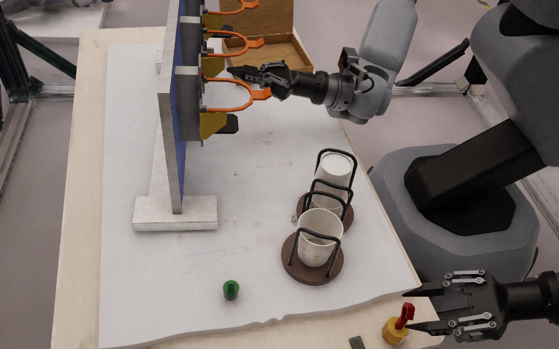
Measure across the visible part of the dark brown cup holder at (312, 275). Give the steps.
Actual size ≈ 10.6 cm
Edges: (281, 249), (342, 267)
Size in pixels = sqrt((342 - 281)^2 + (267 - 249)^2) = 64 px
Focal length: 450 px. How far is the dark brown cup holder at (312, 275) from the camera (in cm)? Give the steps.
Distance from the camera = focal length * actual size / size in pixels = 450 * 10.6 / 64 = 74.5 cm
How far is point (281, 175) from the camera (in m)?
0.892
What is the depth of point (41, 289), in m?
1.347
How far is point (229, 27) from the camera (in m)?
0.967
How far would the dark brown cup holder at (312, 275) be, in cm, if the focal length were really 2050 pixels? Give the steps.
Distance from the camera = focal length * actual size / size in pixels = 2050 * 10.6 / 64 = 339.5 cm
